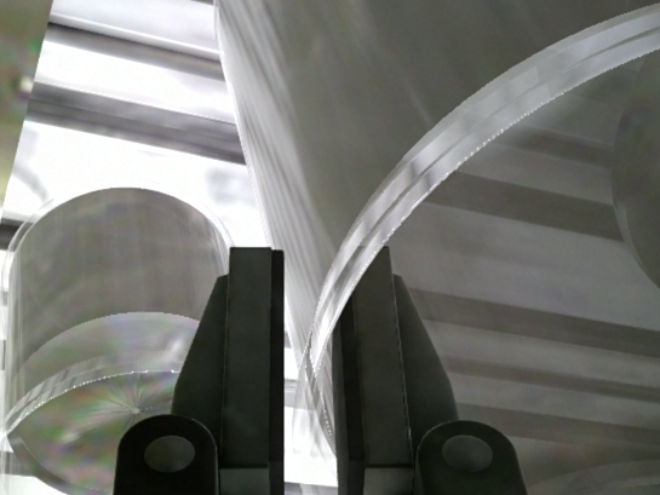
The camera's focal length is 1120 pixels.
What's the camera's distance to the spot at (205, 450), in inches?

4.0 inches from the camera.

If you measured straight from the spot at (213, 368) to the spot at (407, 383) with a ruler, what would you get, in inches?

It's about 0.8 inches.

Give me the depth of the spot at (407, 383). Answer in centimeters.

11.8 centimeters or so.

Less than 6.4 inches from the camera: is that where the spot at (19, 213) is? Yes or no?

No

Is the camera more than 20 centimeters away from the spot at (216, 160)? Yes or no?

Yes

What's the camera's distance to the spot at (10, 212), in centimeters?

28.3 centimeters from the camera.

